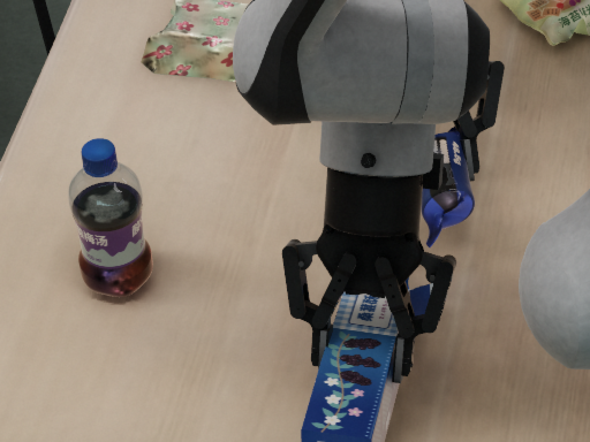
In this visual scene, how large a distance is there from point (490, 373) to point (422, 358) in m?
0.06

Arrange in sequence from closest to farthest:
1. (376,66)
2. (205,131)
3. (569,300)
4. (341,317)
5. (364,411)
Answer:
1. (569,300)
2. (376,66)
3. (364,411)
4. (341,317)
5. (205,131)

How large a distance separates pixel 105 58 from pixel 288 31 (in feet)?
2.13

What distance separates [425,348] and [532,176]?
0.23 meters

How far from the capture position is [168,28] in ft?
6.35

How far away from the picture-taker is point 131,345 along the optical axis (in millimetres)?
1697

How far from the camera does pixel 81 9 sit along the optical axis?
6.627 ft

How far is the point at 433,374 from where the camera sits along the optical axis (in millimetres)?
1660

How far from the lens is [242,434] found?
5.329 feet

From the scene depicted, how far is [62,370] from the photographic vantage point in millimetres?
1682

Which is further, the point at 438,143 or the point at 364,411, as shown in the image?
the point at 438,143

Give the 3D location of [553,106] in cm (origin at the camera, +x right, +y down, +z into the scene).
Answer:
(24.5, -10.9, 188.6)

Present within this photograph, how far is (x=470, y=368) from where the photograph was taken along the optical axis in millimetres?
1663

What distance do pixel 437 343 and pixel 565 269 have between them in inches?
19.08

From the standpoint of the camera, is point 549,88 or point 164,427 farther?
point 549,88

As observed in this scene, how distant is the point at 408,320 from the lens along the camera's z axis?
1.55 metres

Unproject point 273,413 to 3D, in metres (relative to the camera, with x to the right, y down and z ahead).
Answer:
(-0.018, 0.159, 1.638)
